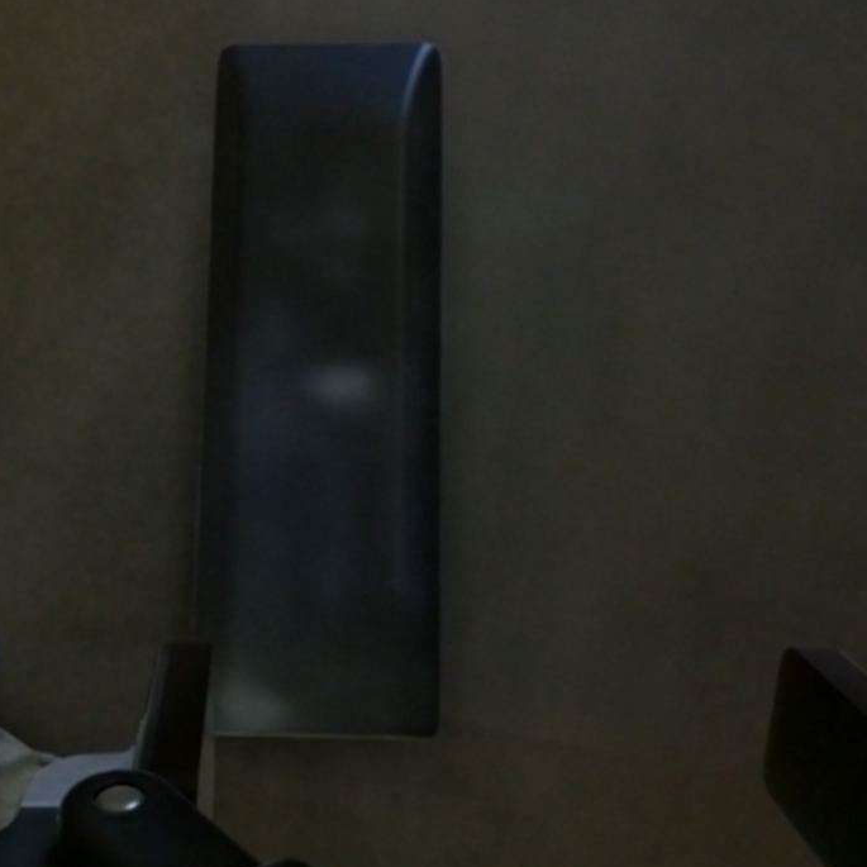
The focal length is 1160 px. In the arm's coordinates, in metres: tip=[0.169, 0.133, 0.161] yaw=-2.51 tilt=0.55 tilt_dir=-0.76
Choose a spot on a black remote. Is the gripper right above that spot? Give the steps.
Black remote: at (284, 384)
Where the gripper would land: (445, 716)
Gap right in the image: about -0.035 m
Gap up in the image: about 0.068 m
Image right, in the arm's axes = (cos(yaw), sin(yaw)) = (cos(-2.51), sin(-2.51)) = (-0.807, -0.590)
Image up, in the arm's axes = (-sin(yaw), cos(yaw)) = (0.590, -0.807)
Move = gap right * image right + gap up * image up = -0.035 * (-0.807, -0.590) + 0.068 * (0.590, -0.807) = (0.068, -0.034) m
Goal = tip + move = (0.169, 0.133) + (0.068, -0.034) = (0.237, 0.099) m
Distance to move = sqrt(0.068^2 + (-0.034)^2) = 0.076 m
Lined up (within 0.02 m)? 0.076 >= 0.02, so no
